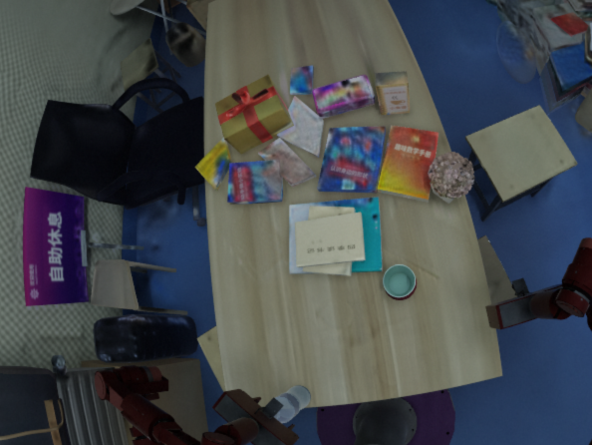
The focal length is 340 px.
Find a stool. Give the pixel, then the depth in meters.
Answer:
(515, 141), 1.093 meters

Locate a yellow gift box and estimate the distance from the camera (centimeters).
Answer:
(239, 112), 101.1 centimeters

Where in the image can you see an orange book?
(419, 151)

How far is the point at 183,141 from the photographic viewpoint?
1.564m

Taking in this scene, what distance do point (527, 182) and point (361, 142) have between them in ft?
2.195

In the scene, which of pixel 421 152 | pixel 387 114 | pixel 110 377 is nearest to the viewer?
pixel 110 377

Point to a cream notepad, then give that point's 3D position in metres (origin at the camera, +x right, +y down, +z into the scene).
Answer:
(333, 240), at (0.098, 0.048, 0.889)

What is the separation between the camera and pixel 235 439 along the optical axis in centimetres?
43.4

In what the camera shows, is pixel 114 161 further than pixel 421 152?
Yes

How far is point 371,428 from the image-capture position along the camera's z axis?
35.56 inches

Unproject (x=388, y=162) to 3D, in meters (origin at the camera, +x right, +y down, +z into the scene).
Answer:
(0.259, -0.172, 0.927)

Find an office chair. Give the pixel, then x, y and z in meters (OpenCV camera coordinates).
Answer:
(158, 145), at (-0.698, -0.395, 1.609)

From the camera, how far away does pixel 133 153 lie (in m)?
1.682

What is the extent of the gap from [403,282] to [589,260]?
1.776ft

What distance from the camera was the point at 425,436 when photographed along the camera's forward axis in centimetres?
106.2

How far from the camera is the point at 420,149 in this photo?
905 millimetres

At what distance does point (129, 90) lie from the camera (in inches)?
59.04

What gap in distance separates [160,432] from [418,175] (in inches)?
33.57

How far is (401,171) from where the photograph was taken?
2.980 feet

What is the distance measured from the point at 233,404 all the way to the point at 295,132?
0.811 m

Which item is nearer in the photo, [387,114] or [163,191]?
[387,114]

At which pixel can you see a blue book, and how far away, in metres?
(347, 158), 0.970 metres

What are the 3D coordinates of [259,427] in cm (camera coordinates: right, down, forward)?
(-7.0, 36.8, 53.5)
